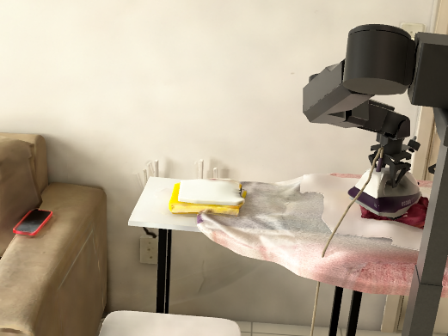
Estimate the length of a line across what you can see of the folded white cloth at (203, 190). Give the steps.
Actual span ≈ 17.6 cm
Opposite edges: (179, 189), (241, 192)
Span in pixels = √((241 - 179)² + (192 - 189)²) = 62 px
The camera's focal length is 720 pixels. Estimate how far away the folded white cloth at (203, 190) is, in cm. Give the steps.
Depth = focal length × actual span / span in pixels = 720 × 17.6 / 62 = 204.4 cm
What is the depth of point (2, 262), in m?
2.043
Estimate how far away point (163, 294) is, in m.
2.161
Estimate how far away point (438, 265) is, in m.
1.357
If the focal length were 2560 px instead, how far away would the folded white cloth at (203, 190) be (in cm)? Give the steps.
Depth = focal length × actual span / span in pixels = 2560 × 17.6 / 62 = 726.7 cm
